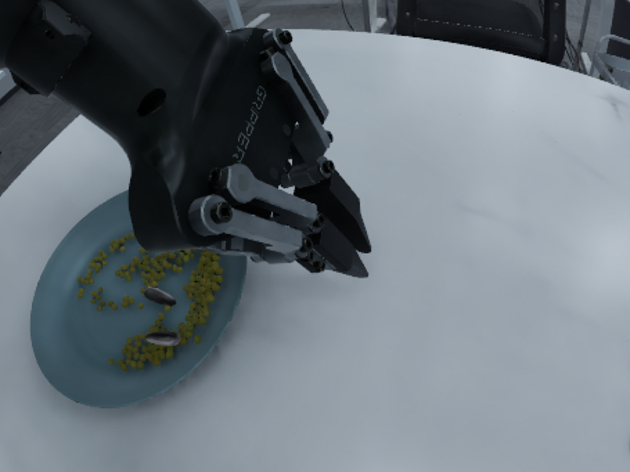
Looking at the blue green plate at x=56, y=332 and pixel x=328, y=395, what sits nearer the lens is pixel x=328, y=395.
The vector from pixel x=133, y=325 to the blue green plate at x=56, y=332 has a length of 6.9 cm.
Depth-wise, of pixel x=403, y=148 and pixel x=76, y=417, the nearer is pixel x=76, y=417.
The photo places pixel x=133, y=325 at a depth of 21.8 cm.
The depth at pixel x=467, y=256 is 22.1 cm.
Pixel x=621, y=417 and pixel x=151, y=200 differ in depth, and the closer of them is pixel x=151, y=200.
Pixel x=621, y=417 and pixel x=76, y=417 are 34.3 cm apart.
